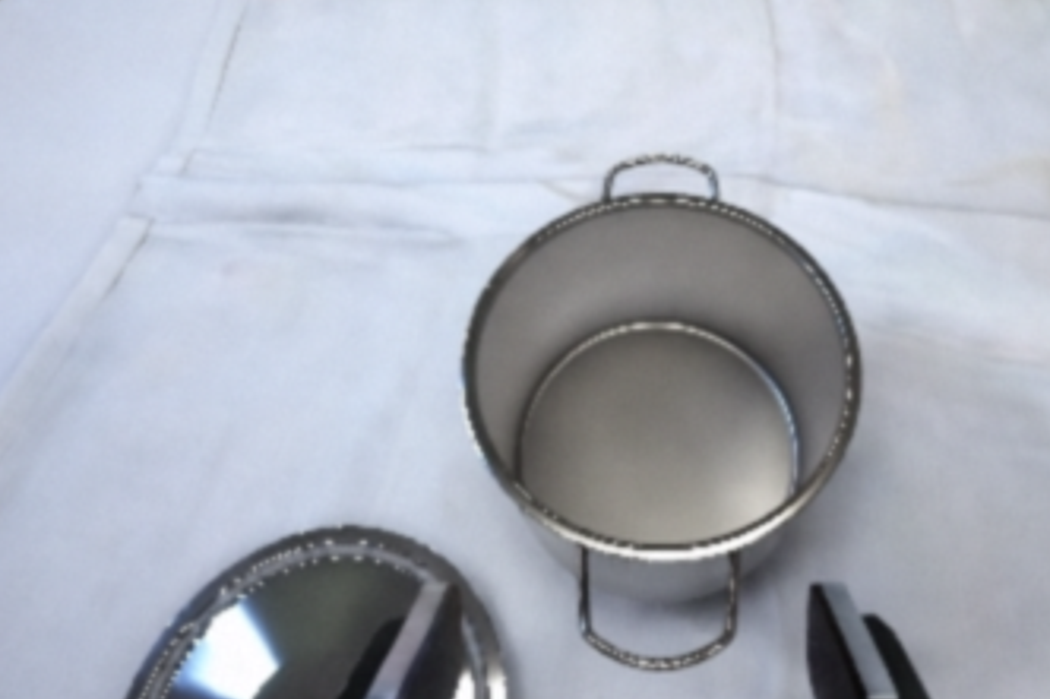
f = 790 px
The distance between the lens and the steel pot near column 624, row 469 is 24.1cm.
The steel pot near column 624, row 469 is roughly 9.5cm across.
